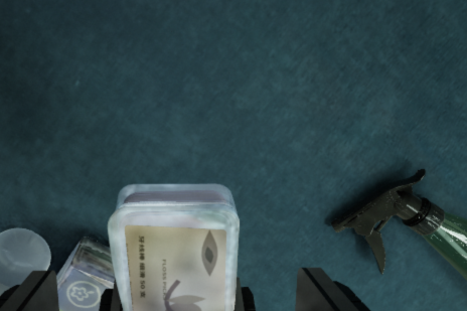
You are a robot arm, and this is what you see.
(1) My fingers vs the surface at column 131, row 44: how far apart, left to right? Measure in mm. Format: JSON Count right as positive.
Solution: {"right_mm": -35}
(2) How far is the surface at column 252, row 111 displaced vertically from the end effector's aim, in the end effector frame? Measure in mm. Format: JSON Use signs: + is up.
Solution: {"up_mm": 61}
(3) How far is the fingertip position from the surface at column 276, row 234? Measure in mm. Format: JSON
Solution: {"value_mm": 258}
